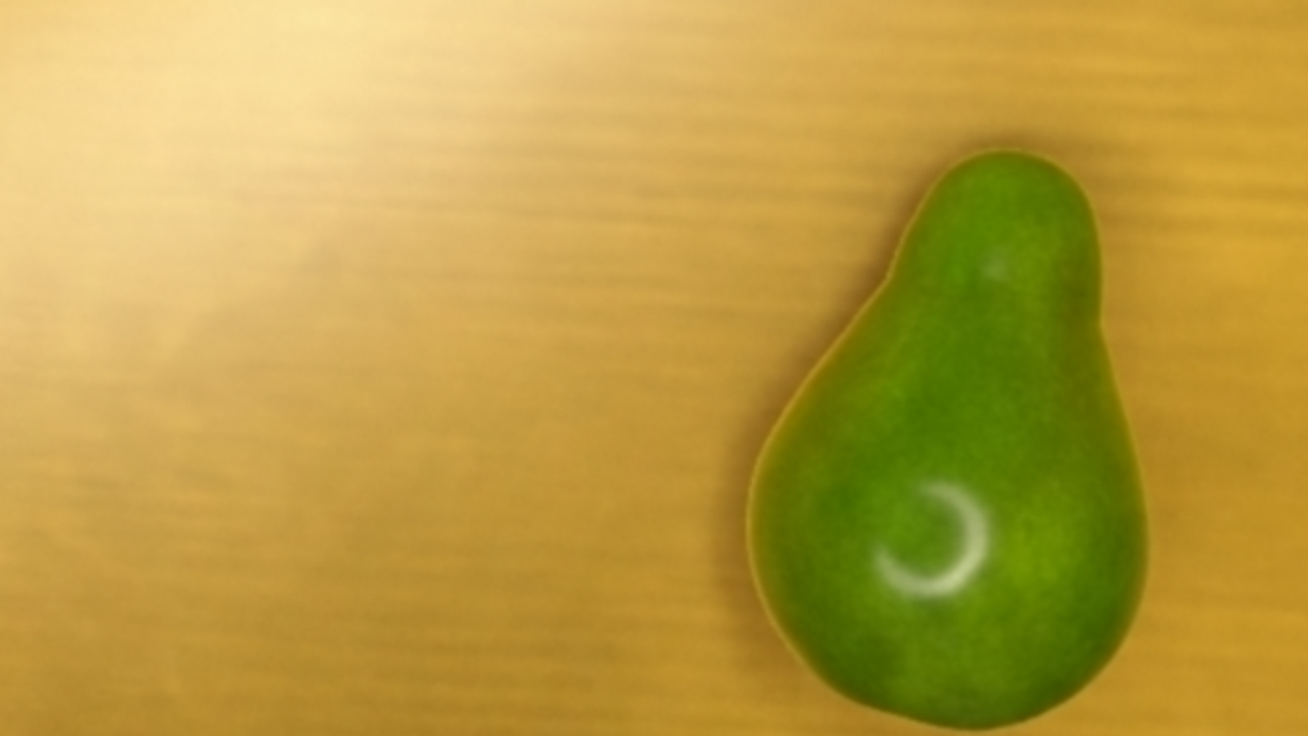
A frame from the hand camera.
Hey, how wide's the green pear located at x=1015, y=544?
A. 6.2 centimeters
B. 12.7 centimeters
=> A. 6.2 centimeters
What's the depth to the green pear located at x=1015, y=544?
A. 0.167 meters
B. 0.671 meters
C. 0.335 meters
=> C. 0.335 meters
